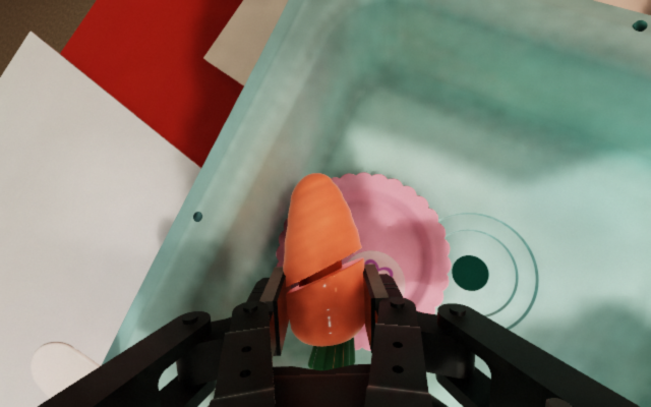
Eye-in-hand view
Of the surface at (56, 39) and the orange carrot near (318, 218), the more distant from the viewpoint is the surface at (56, 39).
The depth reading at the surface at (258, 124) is 5.2 inches.
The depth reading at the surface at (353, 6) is 5.3 inches.
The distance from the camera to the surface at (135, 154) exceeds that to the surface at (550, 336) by 4.7 inches.
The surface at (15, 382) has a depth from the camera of 10.8 inches.
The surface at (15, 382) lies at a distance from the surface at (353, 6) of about 15.0 inches.
